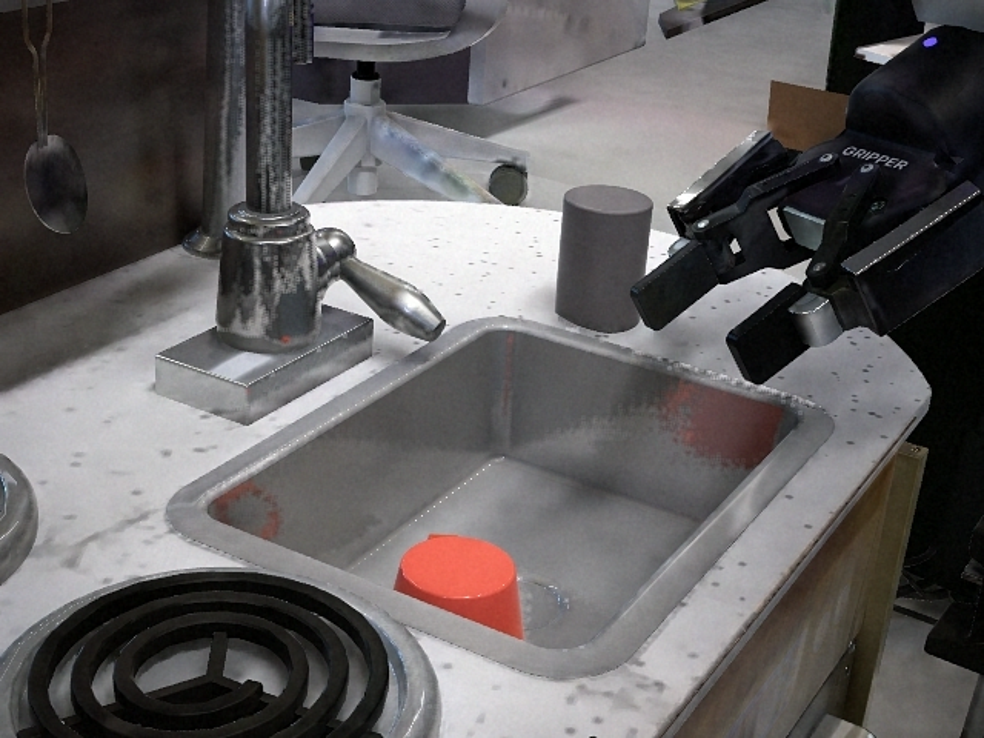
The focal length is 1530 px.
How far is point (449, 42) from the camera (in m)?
2.243
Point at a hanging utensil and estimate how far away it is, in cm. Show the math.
Position in the image: (54, 166)
Edges: (21, 4), (64, 233)
Apparent size = sqrt((64 - 21)^2 + (233 - 4)^2) = 233 px
Physical size ≈ 9.6 cm
Depth = focal length * physical size / apparent size = 1530 * 9.6 / 233 = 63.0 cm
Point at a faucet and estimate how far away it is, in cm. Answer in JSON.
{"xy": [274, 42], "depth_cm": 60.3}
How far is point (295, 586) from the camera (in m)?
0.487
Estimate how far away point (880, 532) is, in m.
0.679
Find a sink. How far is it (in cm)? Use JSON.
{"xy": [621, 449], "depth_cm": 71.9}
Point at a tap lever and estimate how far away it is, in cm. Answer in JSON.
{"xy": [389, 299], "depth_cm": 67.4}
